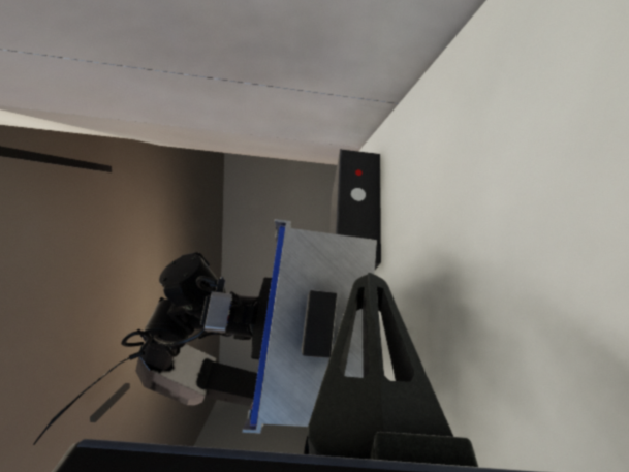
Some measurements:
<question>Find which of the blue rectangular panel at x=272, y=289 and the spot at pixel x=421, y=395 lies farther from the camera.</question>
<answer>The blue rectangular panel at x=272, y=289</answer>
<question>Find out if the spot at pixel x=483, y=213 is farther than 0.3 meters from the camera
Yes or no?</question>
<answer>No</answer>
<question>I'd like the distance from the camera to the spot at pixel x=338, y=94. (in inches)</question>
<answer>18.6 inches</answer>
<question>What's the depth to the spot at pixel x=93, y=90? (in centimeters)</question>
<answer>62.5 centimeters</answer>
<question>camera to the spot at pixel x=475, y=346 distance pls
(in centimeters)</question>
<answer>18.2 centimeters</answer>
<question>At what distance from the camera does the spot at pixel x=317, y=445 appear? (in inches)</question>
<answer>2.3 inches</answer>
